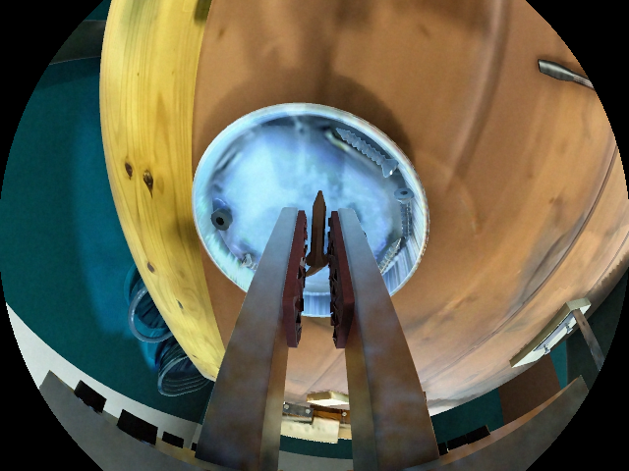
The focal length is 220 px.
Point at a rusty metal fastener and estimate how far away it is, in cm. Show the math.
Position in the image: (318, 215)
Edge pixels: (316, 195), (316, 267)
Size in pixels = 267 - 195 = 72 px
Actual size: about 2.4 cm
Distance from the camera = focal length * actual size / size in pixels = 220 * 2.4 / 72 = 7.3 cm
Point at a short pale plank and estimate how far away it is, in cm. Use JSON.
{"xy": [531, 353], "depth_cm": 12.6}
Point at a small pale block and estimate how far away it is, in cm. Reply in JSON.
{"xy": [314, 398], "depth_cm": 24.1}
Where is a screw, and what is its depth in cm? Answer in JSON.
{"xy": [385, 163], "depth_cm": 6.5}
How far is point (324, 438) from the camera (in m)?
0.25
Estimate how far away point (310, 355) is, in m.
0.17
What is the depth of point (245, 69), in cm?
6.1
